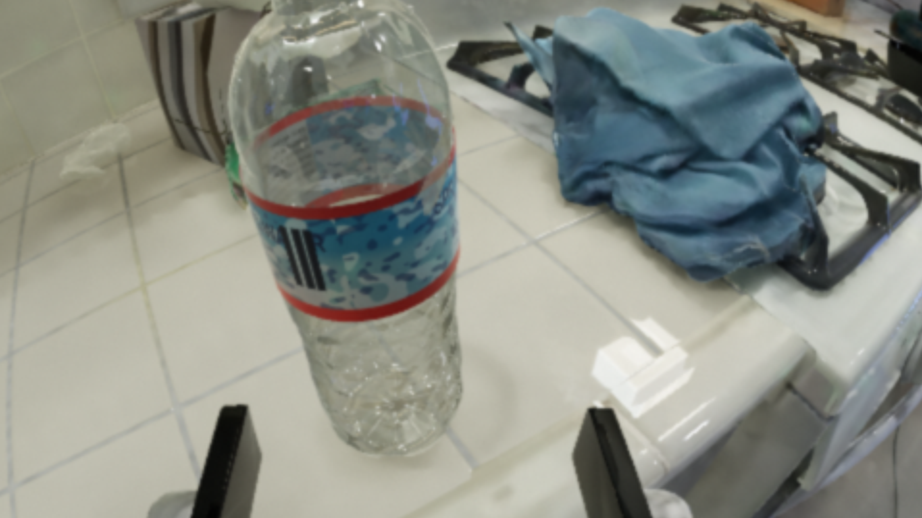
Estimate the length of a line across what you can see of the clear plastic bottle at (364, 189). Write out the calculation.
True size ~ 5.7 cm
Edge pixels: (250, 209), (458, 174)
Size in pixels = sqrt((458 - 250)**2 + (209 - 174)**2) = 211 px
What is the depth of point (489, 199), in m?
0.350
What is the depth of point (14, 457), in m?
0.252
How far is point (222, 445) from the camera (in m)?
0.123
